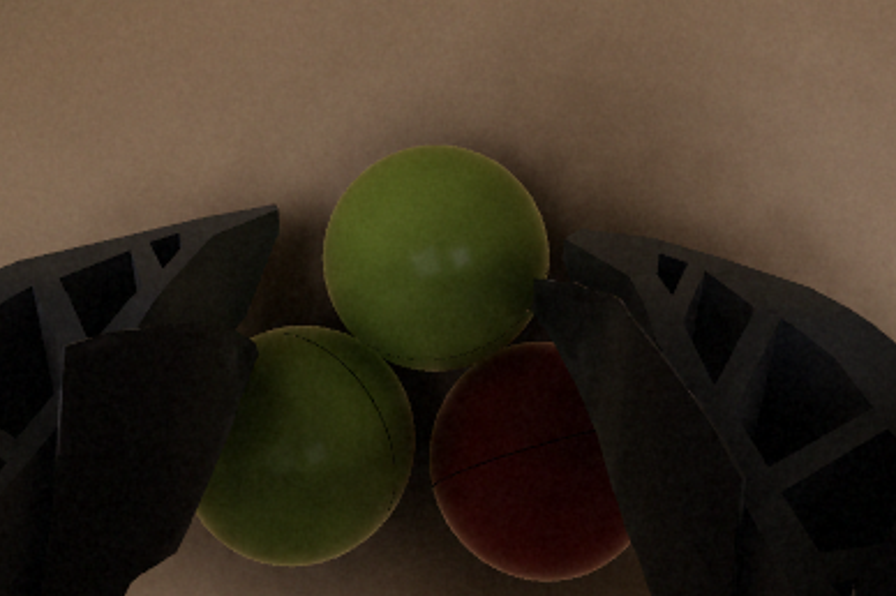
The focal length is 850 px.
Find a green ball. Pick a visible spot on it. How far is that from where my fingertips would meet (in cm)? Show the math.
Where the fingertips would meet: pixel (417, 271), depth ≈ 12.3 cm
Green ball: pixel (439, 234), depth ≈ 11.3 cm
Forward = object depth - fingertip depth = 11.3 - 12.3 = -1.0 cm
Right of the fingertips ≈ 0.4 cm
Down from the fingertips ≈ -0.6 cm
Total distance = √(forward² + right² + down²) = √((-1.0)² + 0.4² + (-0.6)²) = 1.2 cm
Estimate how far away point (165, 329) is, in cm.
7.9
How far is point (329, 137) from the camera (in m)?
0.149
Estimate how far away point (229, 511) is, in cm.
11.2
